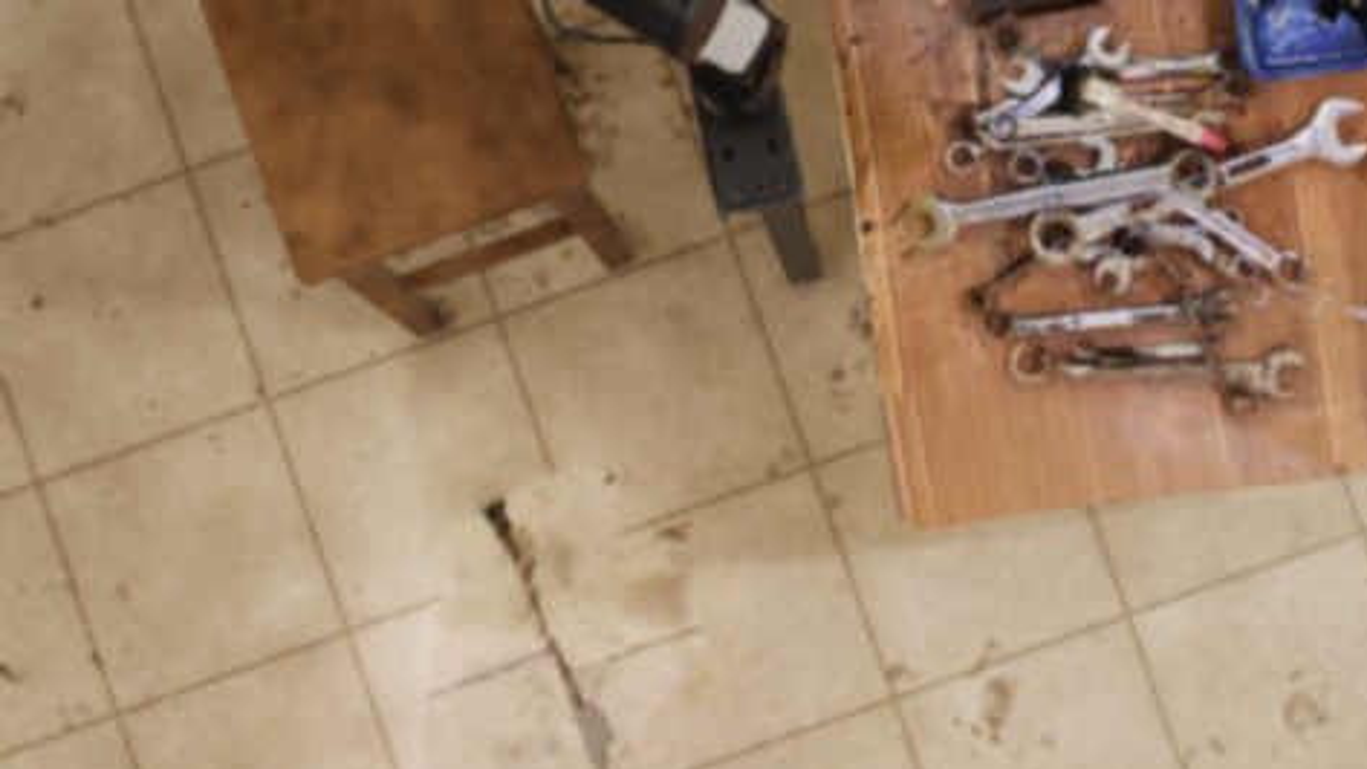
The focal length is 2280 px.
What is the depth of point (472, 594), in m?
2.778
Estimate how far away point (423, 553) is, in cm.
278.0
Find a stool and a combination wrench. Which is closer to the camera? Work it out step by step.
Stool: at (417, 88), depth ≈ 232.7 cm
Combination wrench: at (1215, 226), depth ≈ 202.0 cm
Depths: 202.0 < 232.7
Closer: combination wrench
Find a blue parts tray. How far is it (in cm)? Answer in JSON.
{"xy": [1296, 24], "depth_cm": 203.3}
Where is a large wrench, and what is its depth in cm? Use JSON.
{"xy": [1244, 166], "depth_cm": 201.7}
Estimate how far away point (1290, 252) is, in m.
2.020
